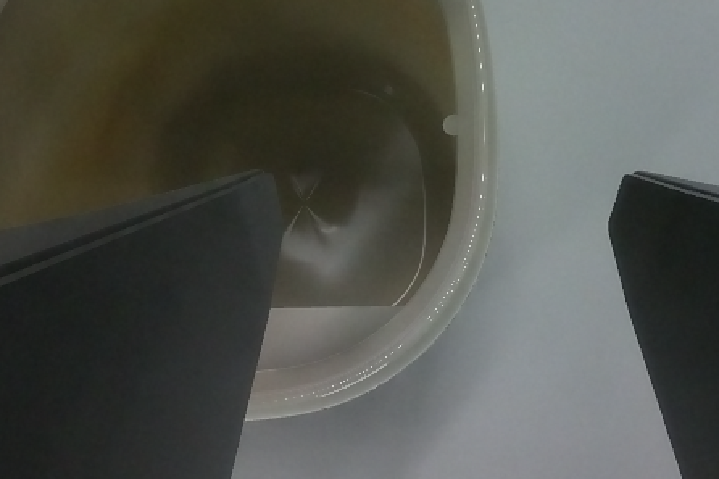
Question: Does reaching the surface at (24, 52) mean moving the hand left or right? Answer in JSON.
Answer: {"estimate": "left"}

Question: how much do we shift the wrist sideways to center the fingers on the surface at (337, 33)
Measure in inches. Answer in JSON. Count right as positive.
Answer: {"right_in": -1.3}

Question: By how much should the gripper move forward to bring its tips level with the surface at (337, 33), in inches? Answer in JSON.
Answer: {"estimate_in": 6.3}

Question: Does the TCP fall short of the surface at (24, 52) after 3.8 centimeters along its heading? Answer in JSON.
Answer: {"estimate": true}

